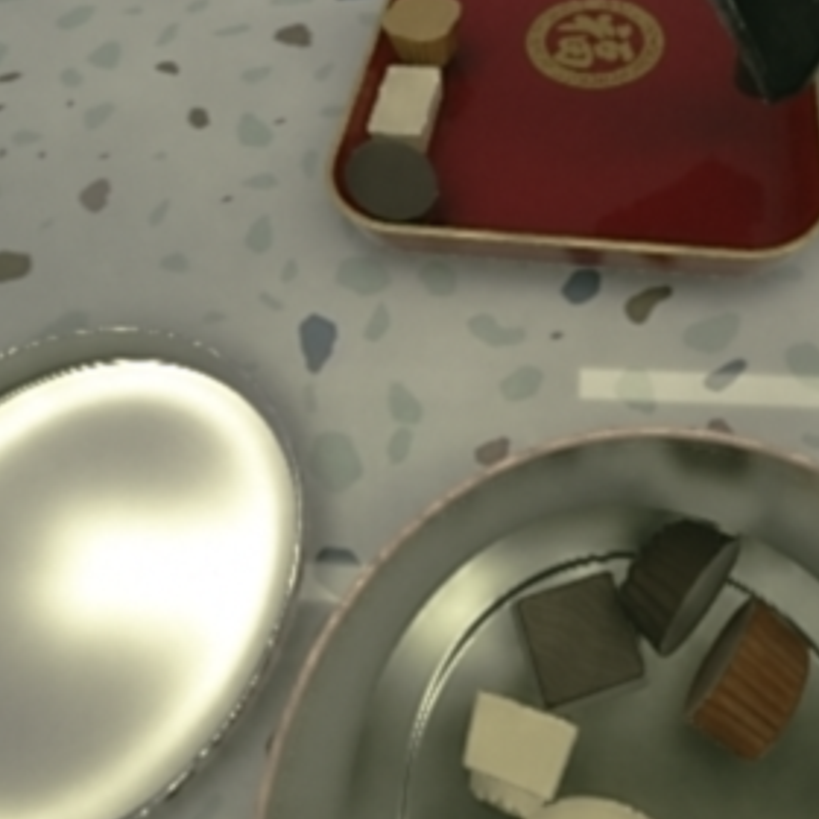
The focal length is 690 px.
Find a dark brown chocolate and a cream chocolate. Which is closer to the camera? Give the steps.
Dark brown chocolate: at (665, 583), depth ≈ 14.9 cm
Cream chocolate: at (410, 86), depth ≈ 26.4 cm
Comparison: 14.9 < 26.4
Answer: dark brown chocolate
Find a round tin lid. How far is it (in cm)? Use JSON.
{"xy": [130, 571], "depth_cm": 19.1}
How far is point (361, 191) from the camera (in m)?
0.23
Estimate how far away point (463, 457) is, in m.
0.20
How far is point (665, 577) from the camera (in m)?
0.15
